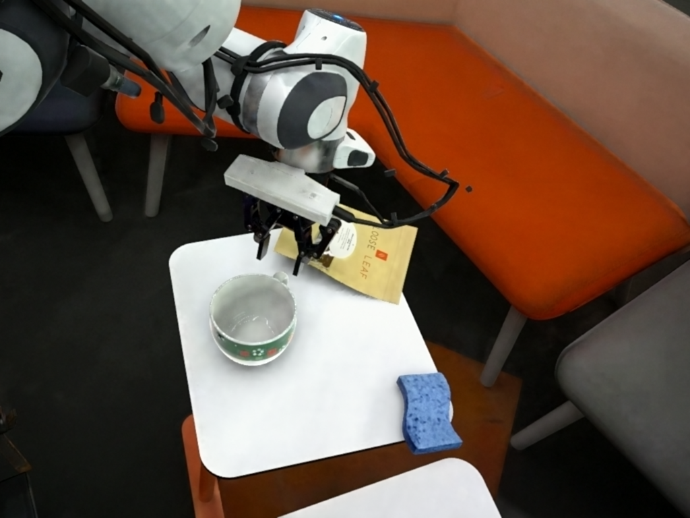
> From where this photo was taken, how far away is the surface at (450, 43)?
A. 1.87 m B. 1.27 m
A.
> Figure out the depth difference between the surface at (534, 166) and the closer blue sponge near (431, 413)
A. 0.43 m B. 0.16 m C. 0.69 m D. 0.27 m
C.
> Find the distance between the surface at (455, 336) and the camera.
A. 0.96 m B. 5.53 m C. 1.72 m D. 3.08 m
C.
> Depth of the surface at (366, 272) from the viewer?
A. 0.22 m B. 0.99 m C. 0.47 m
B.
